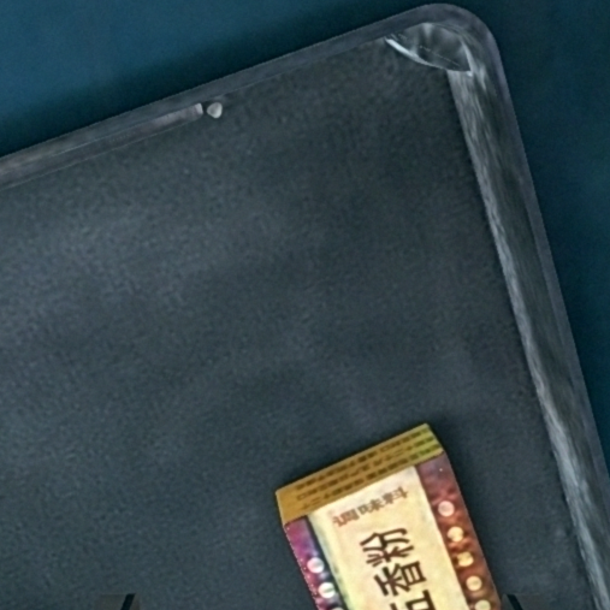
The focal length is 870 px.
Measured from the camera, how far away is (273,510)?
31.0cm

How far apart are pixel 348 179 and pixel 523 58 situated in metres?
0.068

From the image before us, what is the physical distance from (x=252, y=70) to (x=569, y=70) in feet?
0.369

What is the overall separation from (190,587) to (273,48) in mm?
188

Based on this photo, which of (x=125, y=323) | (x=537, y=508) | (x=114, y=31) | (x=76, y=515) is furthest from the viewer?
(x=537, y=508)

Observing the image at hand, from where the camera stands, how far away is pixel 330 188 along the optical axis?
0.895 ft

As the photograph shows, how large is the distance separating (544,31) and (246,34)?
3.73 inches

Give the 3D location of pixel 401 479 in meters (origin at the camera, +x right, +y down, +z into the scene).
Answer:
(0.031, 0.056, 0.286)

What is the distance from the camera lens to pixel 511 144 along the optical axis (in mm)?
244

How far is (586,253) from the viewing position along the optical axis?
11.81 inches

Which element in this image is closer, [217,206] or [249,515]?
[217,206]

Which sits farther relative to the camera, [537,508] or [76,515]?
[537,508]

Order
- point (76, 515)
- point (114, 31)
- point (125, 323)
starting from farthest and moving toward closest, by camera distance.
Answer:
point (76, 515)
point (125, 323)
point (114, 31)

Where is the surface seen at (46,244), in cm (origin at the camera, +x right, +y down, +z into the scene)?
(-7.9, -1.8, 26.5)

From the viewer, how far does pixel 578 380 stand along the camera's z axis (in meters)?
0.272

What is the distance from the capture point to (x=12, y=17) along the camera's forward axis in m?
0.248

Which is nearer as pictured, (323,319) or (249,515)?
(323,319)

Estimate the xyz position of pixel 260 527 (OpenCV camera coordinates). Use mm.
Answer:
(-16, 78, 311)

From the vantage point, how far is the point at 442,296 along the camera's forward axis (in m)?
0.290

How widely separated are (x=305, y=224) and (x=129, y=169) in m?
0.057

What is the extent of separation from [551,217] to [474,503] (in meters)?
0.106

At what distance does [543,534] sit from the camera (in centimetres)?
32.7

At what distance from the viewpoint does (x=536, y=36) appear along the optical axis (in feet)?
0.894
